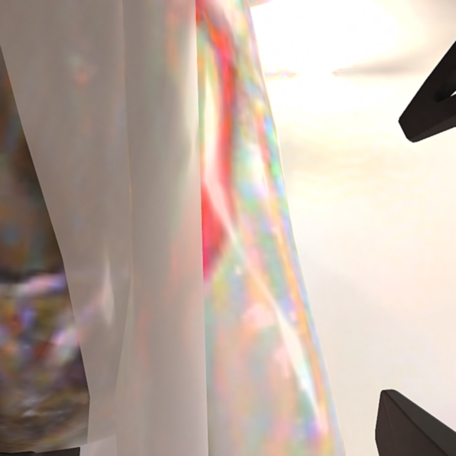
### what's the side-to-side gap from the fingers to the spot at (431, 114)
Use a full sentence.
To line the gripper up with the spot at (431, 114), it needs to move 75 mm to the right.

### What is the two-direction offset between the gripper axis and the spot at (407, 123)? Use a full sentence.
Depth aside, aligning with the spot at (407, 123) needs a move of 70 mm to the right and 41 mm up.

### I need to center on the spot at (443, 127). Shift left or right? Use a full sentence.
From the hand's current position, the spot at (443, 127) is to the right.

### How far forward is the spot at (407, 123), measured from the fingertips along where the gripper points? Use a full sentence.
The remaining forward travel before the fingers are even with the spot at (407, 123) is 101 mm.

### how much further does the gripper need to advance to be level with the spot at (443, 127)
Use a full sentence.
The forward distance from the fingertips along the tool axis to the spot at (443, 127) is 87 mm.

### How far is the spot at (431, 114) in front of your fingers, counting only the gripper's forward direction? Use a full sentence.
Along the tool axis, the spot at (431, 114) sits beyond the tool tip by 93 mm.

